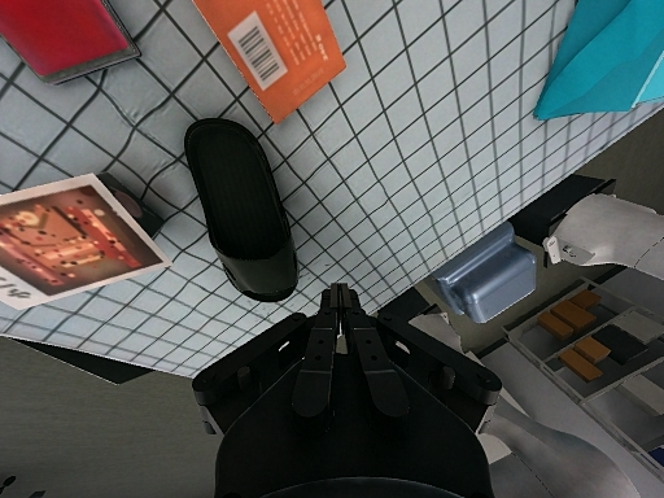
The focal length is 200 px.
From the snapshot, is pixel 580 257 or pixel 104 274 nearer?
pixel 104 274

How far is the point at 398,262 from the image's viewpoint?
0.418 metres

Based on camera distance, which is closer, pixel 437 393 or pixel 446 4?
pixel 437 393

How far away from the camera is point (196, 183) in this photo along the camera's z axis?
22.2 centimetres

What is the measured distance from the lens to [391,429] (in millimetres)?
62

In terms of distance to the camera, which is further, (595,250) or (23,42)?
(595,250)

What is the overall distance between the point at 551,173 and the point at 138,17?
2.138 ft

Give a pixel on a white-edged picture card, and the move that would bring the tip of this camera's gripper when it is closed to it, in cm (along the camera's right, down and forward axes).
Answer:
(64,249), offset (-23.0, -3.9, 0.4)

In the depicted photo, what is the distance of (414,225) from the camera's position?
373mm

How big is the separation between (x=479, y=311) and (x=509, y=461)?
329mm

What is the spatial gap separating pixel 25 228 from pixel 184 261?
0.469 feet

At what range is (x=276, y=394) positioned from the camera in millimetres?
75

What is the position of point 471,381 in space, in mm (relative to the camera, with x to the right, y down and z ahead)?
(56, 53, 79)

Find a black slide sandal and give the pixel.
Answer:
(240, 184)

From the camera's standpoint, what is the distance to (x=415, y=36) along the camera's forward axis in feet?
0.739

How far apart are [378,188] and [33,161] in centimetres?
38.5

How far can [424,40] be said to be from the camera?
229 millimetres

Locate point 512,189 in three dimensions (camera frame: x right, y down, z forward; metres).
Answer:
(0.363, -0.118, 0.396)

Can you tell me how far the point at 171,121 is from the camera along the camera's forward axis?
0.673 ft
